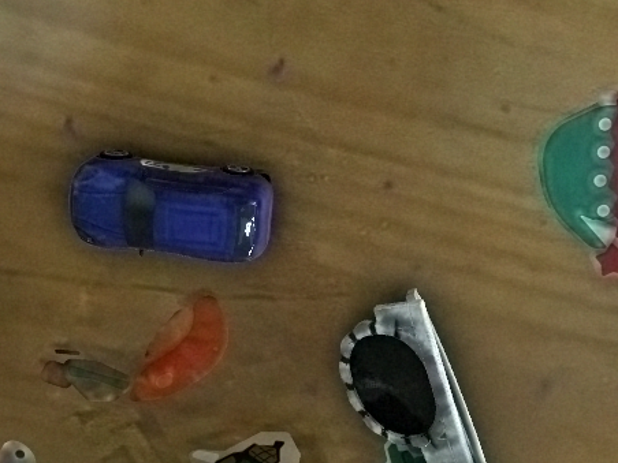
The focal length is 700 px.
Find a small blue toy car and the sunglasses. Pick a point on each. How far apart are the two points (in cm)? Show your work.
Small blue toy car: at (197, 217), depth ≈ 22.8 cm
Sunglasses: at (388, 381), depth ≈ 24.8 cm
Gap in the image plane ≈ 8.7 cm
Depth gap = 24.8 - 22.8 = 2.0 cm
Total distance = √(gap in the image plane² + depth gap²) = √(8.7² + 2.0²) = 8.9 cm
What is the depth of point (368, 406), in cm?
25.6
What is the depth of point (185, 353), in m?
0.263
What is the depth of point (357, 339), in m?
0.252
